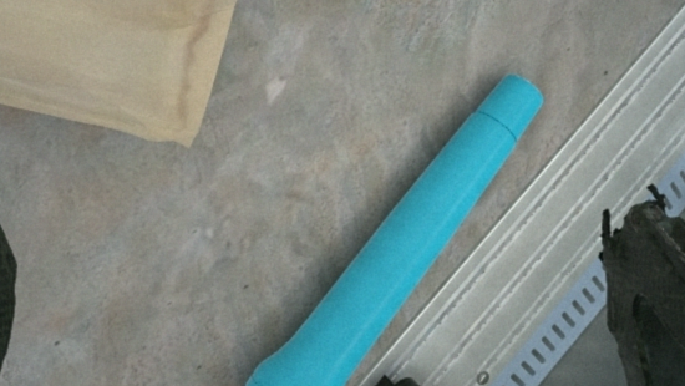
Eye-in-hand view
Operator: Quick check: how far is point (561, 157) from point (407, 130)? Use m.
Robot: Roughly 0.119m.
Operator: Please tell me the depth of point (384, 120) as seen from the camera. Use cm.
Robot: I'd estimate 39.2cm.
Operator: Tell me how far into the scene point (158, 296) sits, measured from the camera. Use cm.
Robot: I'd estimate 36.6cm.
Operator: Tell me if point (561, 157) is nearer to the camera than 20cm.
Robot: no
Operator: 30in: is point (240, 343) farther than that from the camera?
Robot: no
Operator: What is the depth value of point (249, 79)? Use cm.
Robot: Maybe 35.2cm.
